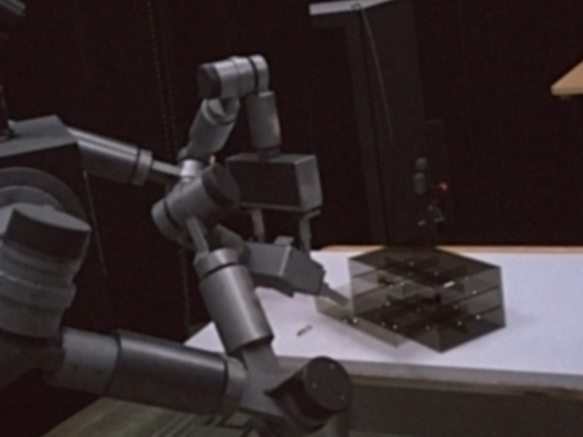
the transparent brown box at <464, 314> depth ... 1.46 m
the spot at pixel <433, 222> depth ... 3.34 m
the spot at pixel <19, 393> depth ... 2.37 m
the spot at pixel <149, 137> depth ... 2.67 m
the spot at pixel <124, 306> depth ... 2.65 m
